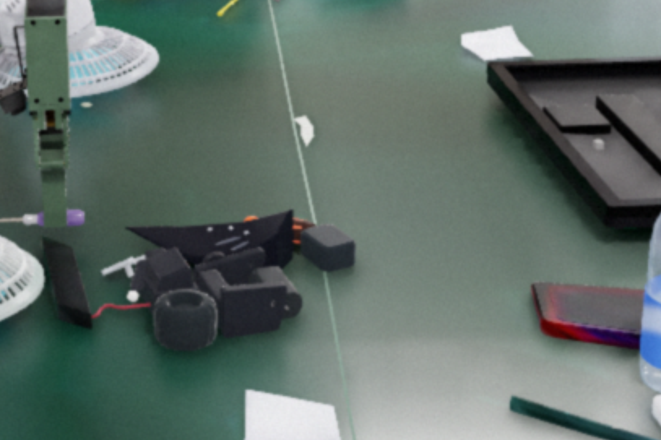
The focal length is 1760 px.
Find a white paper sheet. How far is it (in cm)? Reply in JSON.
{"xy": [263, 416], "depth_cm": 145.9}
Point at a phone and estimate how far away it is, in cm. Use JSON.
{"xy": [559, 310], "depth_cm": 159.2}
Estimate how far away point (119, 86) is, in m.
2.131
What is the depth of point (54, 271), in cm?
168.7
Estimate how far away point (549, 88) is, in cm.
213.7
